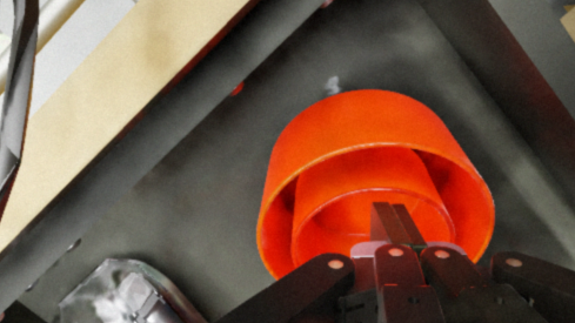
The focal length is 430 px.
Question: please estimate depth for the surface at (369, 287)
Answer: 11.6 cm

Question: please estimate depth for the surface at (546, 102)
Answer: 15.0 cm

Question: please estimate depth for the surface at (191, 261)
Answer: 23.0 cm

Question: please estimate depth for the surface at (273, 13)
Answer: 13.2 cm

